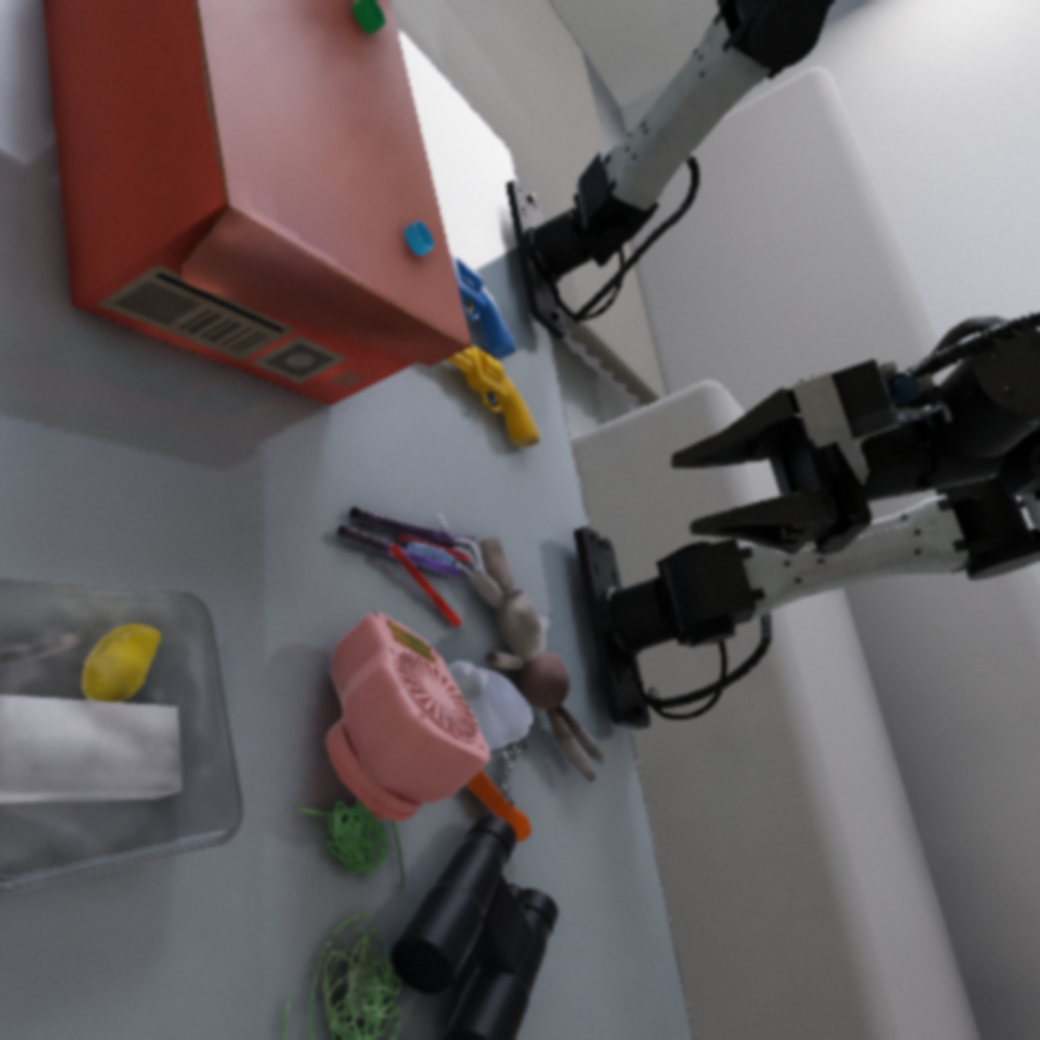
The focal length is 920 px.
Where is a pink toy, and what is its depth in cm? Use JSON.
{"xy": [391, 739], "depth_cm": 49.0}
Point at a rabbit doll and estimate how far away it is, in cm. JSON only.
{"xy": [538, 668], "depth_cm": 74.4}
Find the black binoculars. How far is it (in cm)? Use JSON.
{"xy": [471, 891], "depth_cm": 55.7}
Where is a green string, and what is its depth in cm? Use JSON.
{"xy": [358, 841], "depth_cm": 52.3}
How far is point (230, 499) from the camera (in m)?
0.543
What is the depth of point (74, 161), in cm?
50.8
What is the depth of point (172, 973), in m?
0.409
